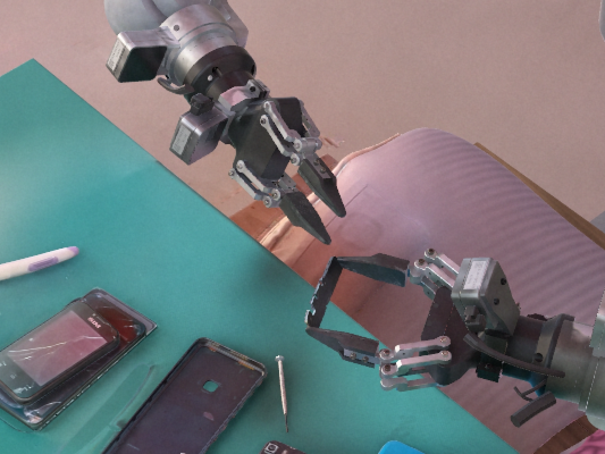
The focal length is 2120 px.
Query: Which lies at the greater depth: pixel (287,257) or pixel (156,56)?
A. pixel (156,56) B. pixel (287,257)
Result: B. pixel (287,257)
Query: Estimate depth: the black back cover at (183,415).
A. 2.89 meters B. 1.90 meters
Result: B. 1.90 meters
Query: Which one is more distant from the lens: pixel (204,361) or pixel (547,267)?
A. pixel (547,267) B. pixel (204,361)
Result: A. pixel (547,267)
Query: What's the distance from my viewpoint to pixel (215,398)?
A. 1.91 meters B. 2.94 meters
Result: A. 1.91 meters
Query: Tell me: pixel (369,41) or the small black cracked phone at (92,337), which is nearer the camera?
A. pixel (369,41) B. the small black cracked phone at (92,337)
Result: B. the small black cracked phone at (92,337)
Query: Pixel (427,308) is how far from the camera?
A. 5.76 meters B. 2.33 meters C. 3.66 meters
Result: B. 2.33 meters
